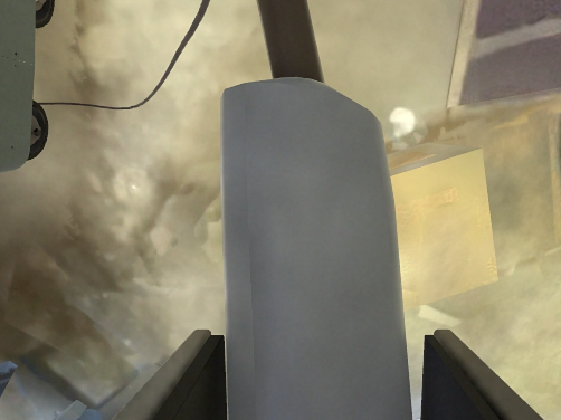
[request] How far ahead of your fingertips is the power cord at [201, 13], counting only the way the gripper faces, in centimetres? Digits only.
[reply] 27.3
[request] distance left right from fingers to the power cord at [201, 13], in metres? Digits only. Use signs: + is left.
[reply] +0.112
